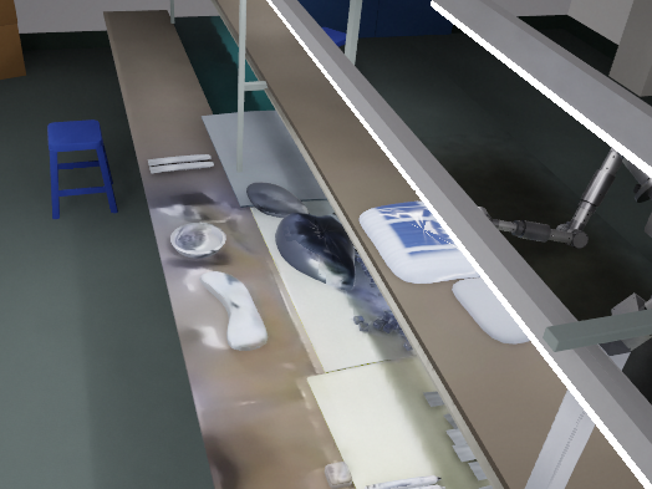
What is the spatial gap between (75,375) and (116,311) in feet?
1.43

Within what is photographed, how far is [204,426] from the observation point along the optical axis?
78.30 inches

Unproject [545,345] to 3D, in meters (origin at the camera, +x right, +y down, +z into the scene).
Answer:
(0.306, 0.140, 1.009)

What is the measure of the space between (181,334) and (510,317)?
1044 millimetres

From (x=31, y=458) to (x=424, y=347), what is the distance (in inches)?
71.13

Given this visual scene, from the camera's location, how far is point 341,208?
2192mm

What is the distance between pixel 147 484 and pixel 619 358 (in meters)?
2.17

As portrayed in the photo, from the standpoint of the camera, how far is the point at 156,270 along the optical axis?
3.74 metres

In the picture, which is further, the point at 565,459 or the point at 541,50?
the point at 541,50

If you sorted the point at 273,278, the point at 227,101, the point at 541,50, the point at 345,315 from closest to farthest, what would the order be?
the point at 541,50 < the point at 345,315 < the point at 273,278 < the point at 227,101

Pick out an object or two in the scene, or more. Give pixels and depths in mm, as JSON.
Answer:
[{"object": "cream board", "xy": [327, 305], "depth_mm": 2430}, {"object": "round tub", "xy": [197, 239], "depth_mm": 2693}]

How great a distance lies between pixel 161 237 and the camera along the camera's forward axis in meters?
2.69

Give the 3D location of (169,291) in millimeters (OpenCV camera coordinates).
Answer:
(-531, 161, 2442)

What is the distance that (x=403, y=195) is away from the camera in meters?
2.26

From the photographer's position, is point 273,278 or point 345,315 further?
point 273,278

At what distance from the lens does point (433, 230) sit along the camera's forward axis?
2.04 meters

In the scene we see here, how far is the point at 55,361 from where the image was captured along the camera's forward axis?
10.377ft

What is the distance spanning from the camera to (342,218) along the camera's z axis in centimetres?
218.3
